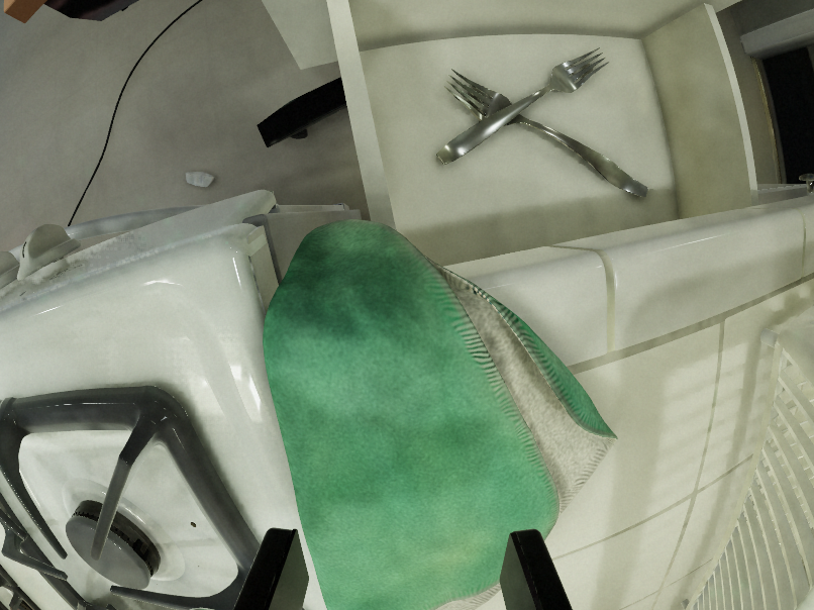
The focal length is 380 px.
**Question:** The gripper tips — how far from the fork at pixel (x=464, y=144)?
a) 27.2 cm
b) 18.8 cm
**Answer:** a

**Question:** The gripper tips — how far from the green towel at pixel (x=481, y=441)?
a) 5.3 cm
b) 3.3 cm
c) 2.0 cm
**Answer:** a

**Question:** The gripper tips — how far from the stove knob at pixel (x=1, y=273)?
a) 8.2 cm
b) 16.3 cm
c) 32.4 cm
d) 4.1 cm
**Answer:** c

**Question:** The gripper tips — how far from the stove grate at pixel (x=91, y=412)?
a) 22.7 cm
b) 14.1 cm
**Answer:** b

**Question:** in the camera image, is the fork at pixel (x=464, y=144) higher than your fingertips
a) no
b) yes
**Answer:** b

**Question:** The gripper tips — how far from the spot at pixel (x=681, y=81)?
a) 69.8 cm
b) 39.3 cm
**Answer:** b

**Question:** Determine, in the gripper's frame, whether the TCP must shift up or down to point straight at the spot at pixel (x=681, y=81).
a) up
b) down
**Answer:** a

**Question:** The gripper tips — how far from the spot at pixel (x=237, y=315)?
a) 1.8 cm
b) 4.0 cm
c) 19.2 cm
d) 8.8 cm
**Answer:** d

